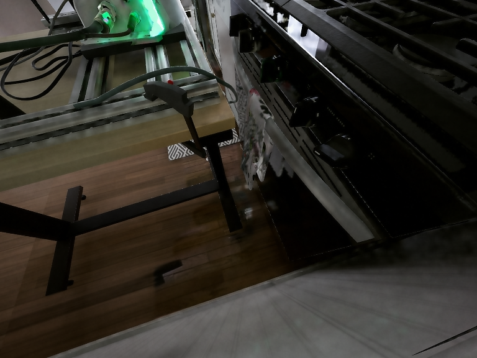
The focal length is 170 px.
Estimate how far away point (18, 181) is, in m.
0.254
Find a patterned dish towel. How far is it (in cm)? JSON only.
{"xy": [249, 164], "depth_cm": 57.4}
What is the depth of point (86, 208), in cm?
114.5
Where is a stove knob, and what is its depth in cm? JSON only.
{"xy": [343, 147], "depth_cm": 23.7}
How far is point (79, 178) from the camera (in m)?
1.272
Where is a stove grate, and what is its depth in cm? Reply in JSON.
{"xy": [454, 110], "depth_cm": 14.0}
